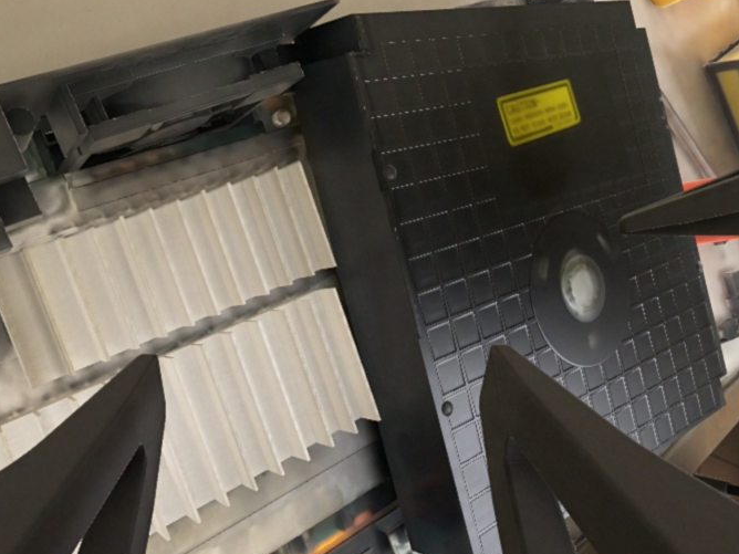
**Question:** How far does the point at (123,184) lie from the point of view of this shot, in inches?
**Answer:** 6.9

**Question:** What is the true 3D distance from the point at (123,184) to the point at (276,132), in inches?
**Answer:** 2.0

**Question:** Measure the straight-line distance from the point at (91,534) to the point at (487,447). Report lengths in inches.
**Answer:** 2.5

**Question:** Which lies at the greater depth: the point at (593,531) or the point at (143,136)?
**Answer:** point at (143,136)

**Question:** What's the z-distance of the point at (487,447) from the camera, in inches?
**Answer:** 4.4

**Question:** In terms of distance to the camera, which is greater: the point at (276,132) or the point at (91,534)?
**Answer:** point at (276,132)

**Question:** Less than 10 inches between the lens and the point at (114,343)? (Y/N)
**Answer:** Y

